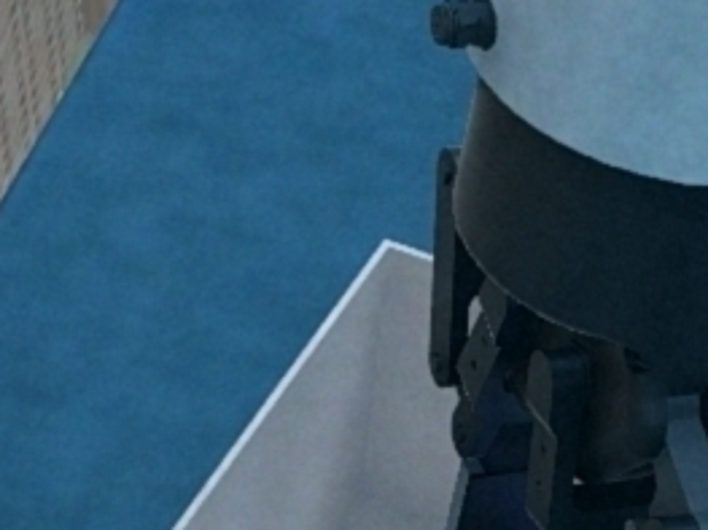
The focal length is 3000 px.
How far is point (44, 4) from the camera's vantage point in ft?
6.349

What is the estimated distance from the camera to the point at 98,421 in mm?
855

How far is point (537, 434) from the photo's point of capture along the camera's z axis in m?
0.648

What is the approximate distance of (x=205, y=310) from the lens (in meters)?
0.887

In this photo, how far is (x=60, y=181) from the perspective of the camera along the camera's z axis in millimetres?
929

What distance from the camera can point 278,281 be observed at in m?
0.896

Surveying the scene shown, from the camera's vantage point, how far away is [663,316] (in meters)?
0.601

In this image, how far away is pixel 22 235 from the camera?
2.990 feet

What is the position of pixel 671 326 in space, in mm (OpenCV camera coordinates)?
(63, 12, 603)

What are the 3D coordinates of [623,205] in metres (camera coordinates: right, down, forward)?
(0.052, -0.011, 0.585)

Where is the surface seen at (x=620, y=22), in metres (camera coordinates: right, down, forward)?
(0.049, -0.044, 0.553)

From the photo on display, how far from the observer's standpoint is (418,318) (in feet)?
2.544
